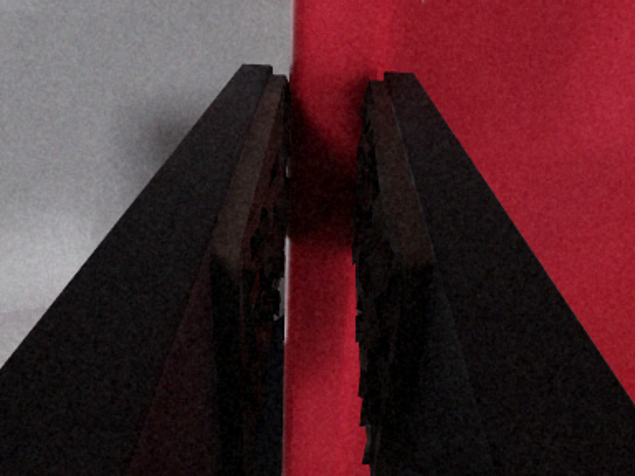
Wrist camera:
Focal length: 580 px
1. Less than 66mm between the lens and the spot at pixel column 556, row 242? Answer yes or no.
no
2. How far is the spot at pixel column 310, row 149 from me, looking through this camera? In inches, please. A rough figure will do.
It's roughly 3in from the lens.
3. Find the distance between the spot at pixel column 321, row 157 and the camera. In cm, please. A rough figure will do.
Close to 8cm.
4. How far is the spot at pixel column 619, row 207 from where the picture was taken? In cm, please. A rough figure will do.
About 13cm.
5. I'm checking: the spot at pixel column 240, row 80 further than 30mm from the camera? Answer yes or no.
yes
